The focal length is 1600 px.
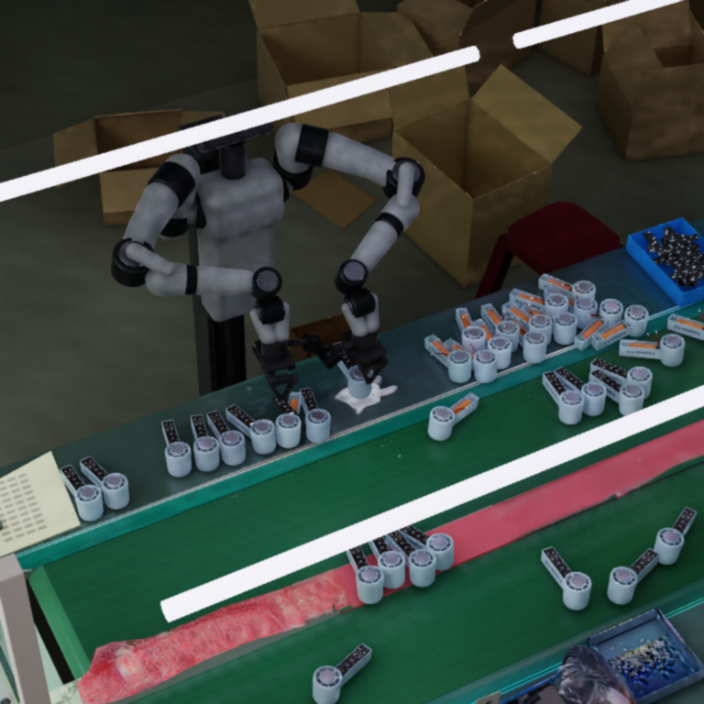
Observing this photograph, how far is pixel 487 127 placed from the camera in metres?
5.225

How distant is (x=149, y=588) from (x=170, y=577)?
5.1cm

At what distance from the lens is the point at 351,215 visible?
537.2cm

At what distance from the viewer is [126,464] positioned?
3.599 metres

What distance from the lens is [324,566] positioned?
3405 millimetres

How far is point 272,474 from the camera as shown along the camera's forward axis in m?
3.585

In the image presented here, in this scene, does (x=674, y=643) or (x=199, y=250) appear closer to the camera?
(x=674, y=643)

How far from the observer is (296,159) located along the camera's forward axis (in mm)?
3587

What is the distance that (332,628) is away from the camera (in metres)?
3.291

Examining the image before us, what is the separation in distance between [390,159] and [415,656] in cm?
110.6

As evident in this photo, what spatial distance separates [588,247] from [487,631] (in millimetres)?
1625

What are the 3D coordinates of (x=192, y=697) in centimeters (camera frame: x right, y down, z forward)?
(-31.5, 68.4, 316.7)

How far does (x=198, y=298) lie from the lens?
402.6cm

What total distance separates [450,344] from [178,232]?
724 millimetres

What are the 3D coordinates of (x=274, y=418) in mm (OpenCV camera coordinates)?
(-180, 154, 3708)

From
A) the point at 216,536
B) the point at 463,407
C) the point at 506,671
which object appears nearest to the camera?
the point at 506,671

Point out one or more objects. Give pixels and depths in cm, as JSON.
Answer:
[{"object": "handheld fan", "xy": [322, 423], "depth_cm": 361.0}, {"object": "red strip", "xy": [486, 534], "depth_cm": 346.4}, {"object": "cream rectangular sheet", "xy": [38, 505], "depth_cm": 350.4}]

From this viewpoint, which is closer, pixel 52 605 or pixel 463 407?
pixel 52 605
